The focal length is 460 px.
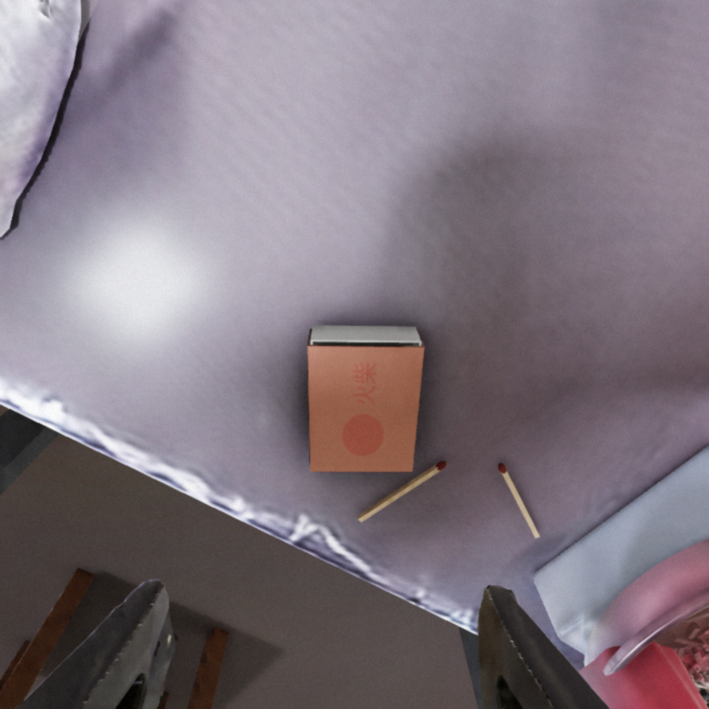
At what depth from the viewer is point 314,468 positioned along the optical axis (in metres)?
0.154

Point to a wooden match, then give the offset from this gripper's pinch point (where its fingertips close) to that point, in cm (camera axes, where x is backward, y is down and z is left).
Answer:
(388, 501), offset (-8.5, 0.7, -1.9)

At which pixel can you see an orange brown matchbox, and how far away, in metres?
[380, 397], 0.143 metres

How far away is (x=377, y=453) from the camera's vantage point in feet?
0.500

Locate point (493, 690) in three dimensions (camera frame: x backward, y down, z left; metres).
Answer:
(-0.082, 0.060, -0.025)

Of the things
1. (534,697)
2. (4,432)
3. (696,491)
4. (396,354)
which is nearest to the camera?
(534,697)

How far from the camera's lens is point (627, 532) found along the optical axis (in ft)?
0.576

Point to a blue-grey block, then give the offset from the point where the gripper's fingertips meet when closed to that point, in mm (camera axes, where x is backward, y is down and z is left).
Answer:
[597, 576], offset (-83, 35, -99)

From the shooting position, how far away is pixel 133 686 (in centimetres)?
7.8

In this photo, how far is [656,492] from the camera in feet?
0.576

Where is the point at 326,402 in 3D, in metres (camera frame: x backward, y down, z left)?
(-0.143, 0.015, 0.009)

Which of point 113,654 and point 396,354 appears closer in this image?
point 113,654

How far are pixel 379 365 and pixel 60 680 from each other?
0.099m

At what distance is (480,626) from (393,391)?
0.068 metres

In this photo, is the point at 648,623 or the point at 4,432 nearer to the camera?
the point at 648,623

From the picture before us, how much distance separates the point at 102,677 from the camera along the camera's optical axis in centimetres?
6.5

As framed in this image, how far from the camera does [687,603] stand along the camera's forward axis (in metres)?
0.135

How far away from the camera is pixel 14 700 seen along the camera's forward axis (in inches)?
23.18

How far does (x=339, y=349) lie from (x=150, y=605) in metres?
0.078

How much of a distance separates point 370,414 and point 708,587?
112 millimetres
